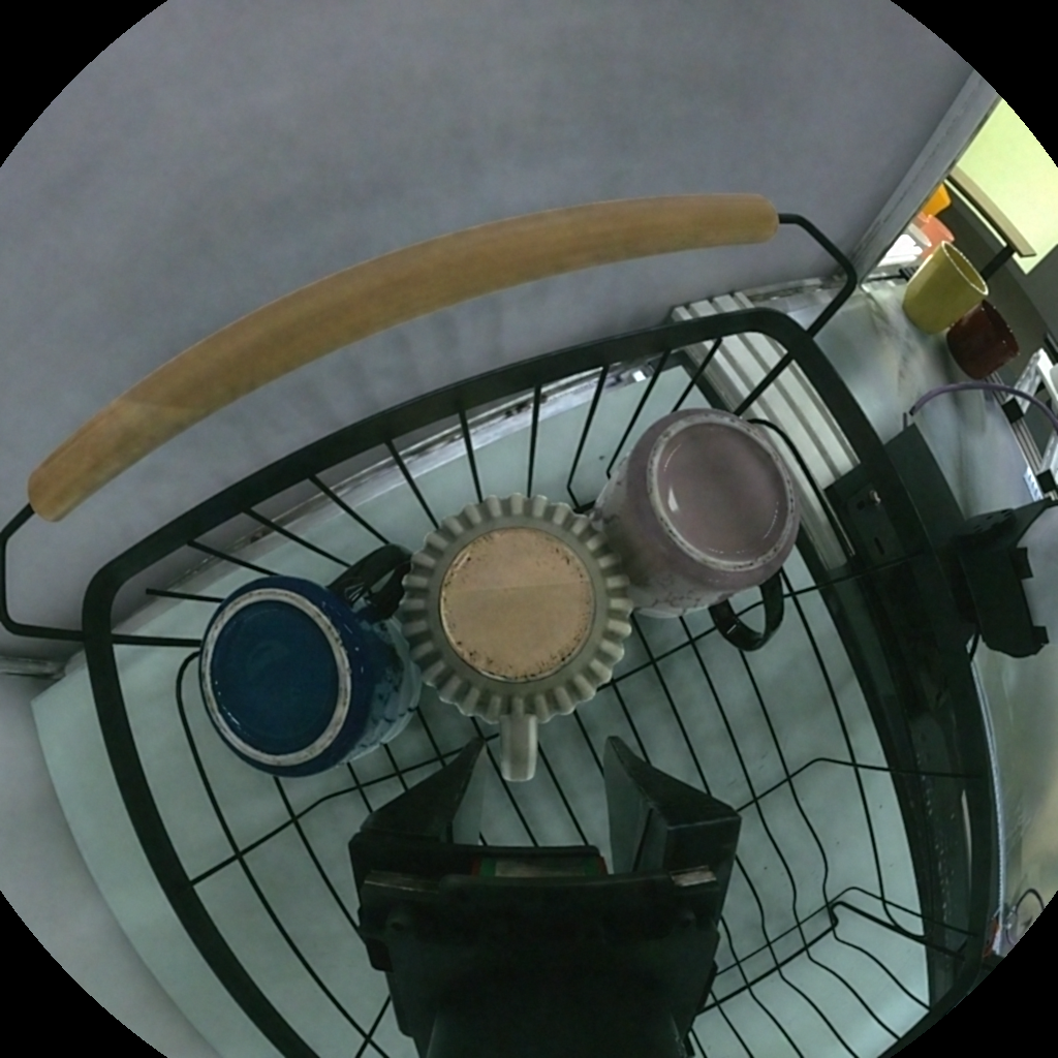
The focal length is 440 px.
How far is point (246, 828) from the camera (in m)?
0.21
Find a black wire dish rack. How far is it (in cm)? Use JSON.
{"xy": [355, 308], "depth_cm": 8.5}
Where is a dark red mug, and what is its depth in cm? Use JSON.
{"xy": [968, 342], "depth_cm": 32.7}
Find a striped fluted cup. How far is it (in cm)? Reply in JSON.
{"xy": [537, 589], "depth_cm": 16.4}
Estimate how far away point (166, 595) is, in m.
0.12
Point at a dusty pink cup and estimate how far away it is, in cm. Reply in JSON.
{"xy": [711, 475], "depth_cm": 17.3}
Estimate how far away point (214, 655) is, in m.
0.14
